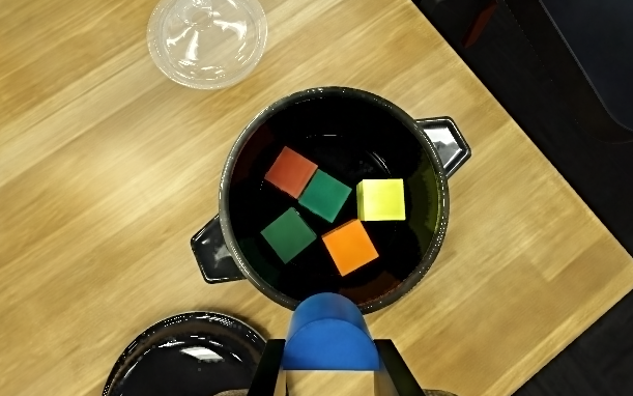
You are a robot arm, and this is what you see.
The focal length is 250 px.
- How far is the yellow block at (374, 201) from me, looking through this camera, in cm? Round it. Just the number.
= 16
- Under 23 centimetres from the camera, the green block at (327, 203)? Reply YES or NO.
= YES
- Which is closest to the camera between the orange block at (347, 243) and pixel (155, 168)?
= orange block at (347, 243)
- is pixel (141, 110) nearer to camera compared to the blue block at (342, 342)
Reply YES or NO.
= NO
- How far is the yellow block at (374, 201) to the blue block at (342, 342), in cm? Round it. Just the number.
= 9
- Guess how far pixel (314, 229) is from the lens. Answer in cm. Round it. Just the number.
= 18
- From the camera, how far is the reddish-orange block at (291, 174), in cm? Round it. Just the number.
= 16
